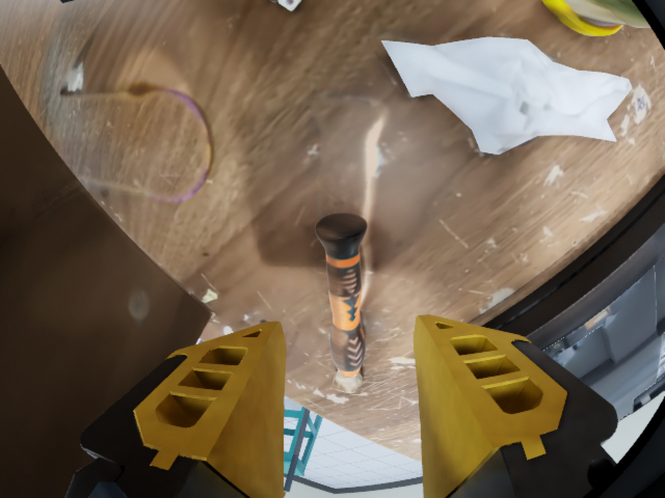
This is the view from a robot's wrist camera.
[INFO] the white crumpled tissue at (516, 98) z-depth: 8.2 centimetres
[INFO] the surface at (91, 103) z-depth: 10.7 centimetres
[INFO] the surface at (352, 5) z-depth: 7.9 centimetres
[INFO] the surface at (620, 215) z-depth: 9.7 centimetres
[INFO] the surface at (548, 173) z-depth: 9.8 centimetres
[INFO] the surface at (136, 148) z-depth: 11.9 centimetres
